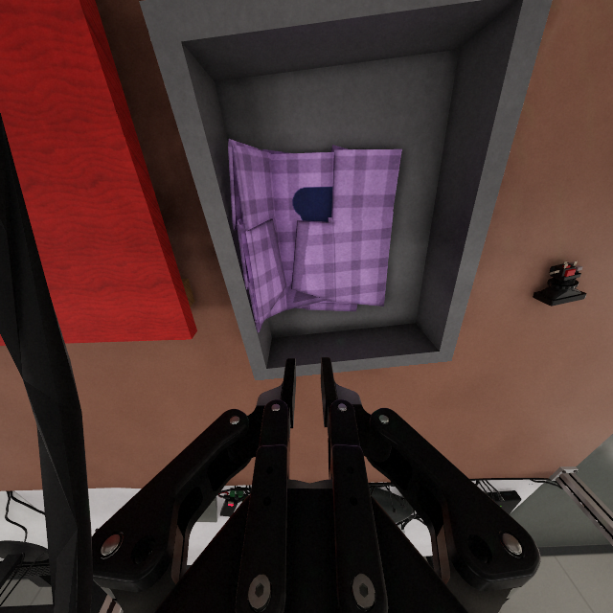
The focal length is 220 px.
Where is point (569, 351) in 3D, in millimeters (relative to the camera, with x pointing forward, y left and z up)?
(439, -519, -90)

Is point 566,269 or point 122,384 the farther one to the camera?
point 122,384

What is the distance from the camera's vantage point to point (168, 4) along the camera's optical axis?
158mm

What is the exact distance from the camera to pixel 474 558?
0.202 ft

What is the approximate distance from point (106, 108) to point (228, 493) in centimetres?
89.0

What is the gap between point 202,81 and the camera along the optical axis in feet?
0.657

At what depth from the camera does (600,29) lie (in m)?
0.226

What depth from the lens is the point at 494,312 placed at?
0.388 meters

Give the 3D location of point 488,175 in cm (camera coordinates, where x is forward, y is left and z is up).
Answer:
(21.6, -17.7, 12.7)

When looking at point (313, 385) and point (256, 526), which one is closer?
point (256, 526)

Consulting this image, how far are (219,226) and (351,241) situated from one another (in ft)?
0.540

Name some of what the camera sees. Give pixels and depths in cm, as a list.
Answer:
- small black gadget [563, 292]: 34.0 cm

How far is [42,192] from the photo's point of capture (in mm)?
215

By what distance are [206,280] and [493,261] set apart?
444mm

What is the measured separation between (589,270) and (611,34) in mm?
291

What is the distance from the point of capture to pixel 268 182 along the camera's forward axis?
26.2cm

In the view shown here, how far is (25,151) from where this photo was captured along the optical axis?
19.9cm

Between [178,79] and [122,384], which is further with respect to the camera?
[122,384]
